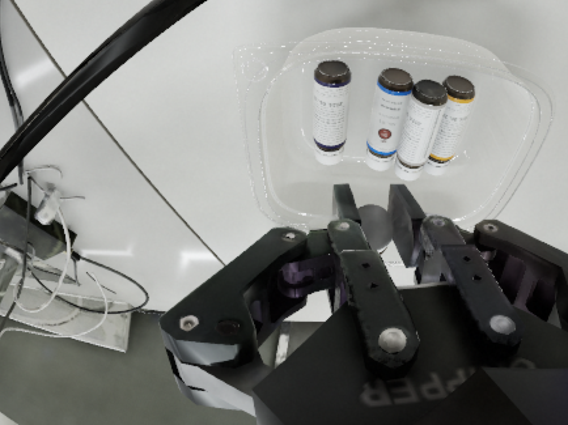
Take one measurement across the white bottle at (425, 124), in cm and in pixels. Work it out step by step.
Actual span: about 2.3 cm
Edge pixels: (404, 118), (438, 129)
Apparent span = sqrt((438 - 404)^2 + (129 - 118)^2) = 36 px
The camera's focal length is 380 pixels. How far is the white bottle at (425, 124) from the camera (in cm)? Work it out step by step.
Depth = focal length * actual span / apparent span = 380 * 2.3 / 36 = 24.3 cm
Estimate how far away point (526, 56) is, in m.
0.213
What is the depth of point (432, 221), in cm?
12.7
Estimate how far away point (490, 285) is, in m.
0.086
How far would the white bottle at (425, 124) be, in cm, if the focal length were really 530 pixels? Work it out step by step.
Depth = focal length * actual span / apparent span = 530 * 2.3 / 36 = 33.9 cm
